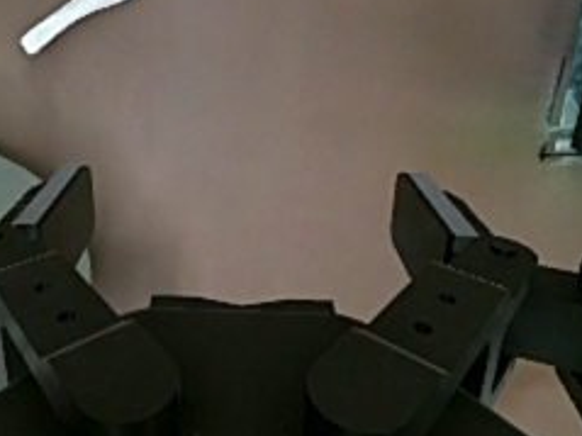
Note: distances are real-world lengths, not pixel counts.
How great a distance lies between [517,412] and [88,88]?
21.78 inches

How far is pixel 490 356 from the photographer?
9.3cm

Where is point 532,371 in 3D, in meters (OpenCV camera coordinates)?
(0.239, 0.147, 0.610)

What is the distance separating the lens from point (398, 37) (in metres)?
0.444

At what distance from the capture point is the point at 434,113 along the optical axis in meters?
0.477

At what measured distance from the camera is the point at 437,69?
45.9cm

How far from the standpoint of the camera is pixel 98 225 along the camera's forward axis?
0.510m

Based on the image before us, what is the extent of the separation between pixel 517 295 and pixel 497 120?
1.385ft

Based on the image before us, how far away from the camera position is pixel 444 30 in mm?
443

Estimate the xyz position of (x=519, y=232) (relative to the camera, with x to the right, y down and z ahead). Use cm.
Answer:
(20.9, 0.7, 53.6)

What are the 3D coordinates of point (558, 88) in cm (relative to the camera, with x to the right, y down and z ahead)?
(22.5, -11.6, 47.3)

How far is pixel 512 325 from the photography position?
0.111 metres

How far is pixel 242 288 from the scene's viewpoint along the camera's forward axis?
55.1 centimetres

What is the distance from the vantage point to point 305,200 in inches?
20.05

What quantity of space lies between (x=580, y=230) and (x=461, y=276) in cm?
50.4
